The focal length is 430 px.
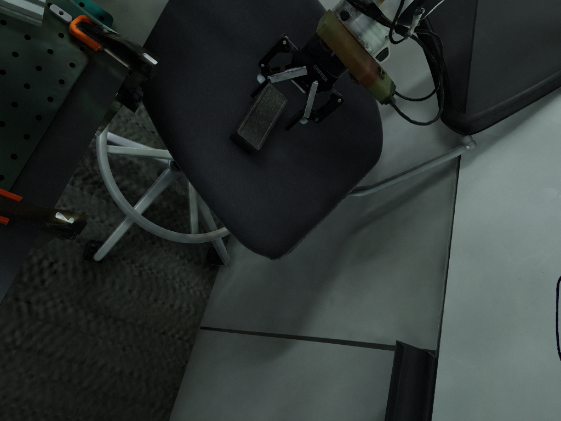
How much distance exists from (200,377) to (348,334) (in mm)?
600

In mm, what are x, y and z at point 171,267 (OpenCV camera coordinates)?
(-355, 185, 1393)

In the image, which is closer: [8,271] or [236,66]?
[8,271]

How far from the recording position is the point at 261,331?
111.5 centimetres

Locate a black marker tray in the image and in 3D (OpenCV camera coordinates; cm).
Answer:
(409, 380), at (20.0, 26.3, 66.2)

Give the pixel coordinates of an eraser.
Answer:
(243, 135)

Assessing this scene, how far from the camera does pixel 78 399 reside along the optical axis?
3.853ft

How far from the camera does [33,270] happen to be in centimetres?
116.6

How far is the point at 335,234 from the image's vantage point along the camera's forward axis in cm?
104.0

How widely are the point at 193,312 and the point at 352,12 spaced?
3.588 ft

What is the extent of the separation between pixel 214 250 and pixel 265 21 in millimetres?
819

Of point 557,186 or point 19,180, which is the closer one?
point 19,180

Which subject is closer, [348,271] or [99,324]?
[348,271]

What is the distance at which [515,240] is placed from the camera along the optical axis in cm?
66.1

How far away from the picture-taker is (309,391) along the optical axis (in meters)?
0.88

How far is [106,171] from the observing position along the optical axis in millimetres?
1076

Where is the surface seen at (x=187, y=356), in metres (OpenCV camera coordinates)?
(-0.299, 0.468, 1.372)

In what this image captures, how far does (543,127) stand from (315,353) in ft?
2.00

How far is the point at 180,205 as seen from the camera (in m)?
1.45
